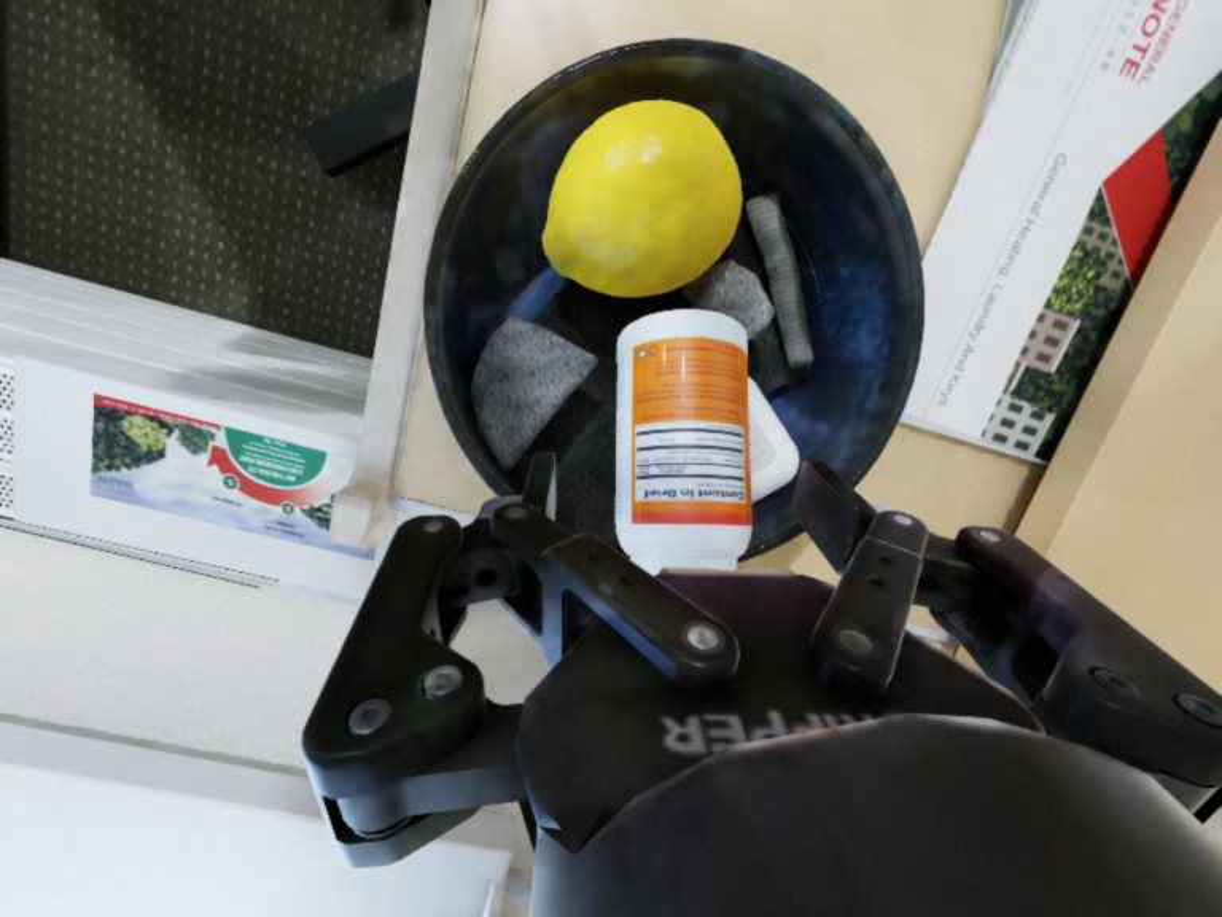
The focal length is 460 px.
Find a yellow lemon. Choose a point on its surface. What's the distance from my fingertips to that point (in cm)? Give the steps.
Where the fingertips would meet: at (671, 465), depth ≈ 17.3 cm
Yellow lemon: at (643, 225), depth ≈ 15.0 cm
Ahead = object depth - fingertip depth = 15.0 - 17.3 = -2.3 cm
Right of the fingertips ≈ -1.2 cm
Down from the fingertips ≈ -7.9 cm
Total distance = sqrt(ahead^2 + right^2 + down^2) = sqrt((-2.3)^2 + (-1.2)^2 + (-7.9)^2) = 8.3 cm
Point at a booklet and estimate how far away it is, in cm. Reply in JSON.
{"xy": [1009, 23], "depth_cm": 20.4}
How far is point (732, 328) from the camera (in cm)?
15.8
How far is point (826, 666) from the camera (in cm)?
7.2
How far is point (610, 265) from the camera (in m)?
0.163
